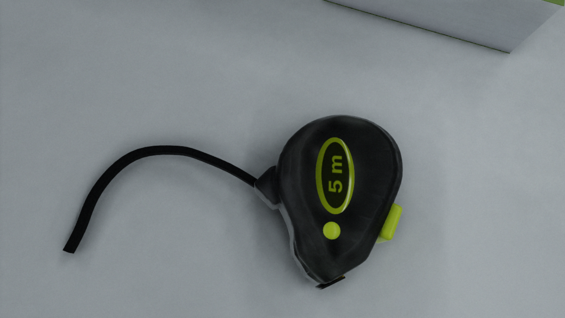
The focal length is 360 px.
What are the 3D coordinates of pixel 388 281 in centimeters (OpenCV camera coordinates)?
(5.6, 6.5, 19.1)

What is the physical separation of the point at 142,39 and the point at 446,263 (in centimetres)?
22.4

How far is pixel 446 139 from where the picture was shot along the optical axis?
0.719ft

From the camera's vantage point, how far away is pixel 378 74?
0.755 feet

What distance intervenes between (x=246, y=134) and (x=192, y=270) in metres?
0.08

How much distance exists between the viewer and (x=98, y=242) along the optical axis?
18.8cm

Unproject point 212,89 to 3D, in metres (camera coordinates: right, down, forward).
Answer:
(-0.042, -0.042, 0.219)

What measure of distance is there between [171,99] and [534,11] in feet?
0.71

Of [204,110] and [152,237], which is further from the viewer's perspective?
[204,110]

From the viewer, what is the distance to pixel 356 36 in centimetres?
23.8

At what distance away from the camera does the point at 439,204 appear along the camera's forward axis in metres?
0.21

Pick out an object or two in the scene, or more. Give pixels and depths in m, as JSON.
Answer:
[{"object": "black tape measure", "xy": [356, 165], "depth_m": 0.170}]

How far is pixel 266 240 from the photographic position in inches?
7.63

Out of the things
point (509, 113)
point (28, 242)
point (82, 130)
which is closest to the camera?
point (28, 242)

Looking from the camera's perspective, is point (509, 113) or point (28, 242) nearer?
point (28, 242)

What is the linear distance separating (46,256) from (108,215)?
35 millimetres

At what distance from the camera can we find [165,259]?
187 millimetres

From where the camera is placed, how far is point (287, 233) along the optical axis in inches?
7.70
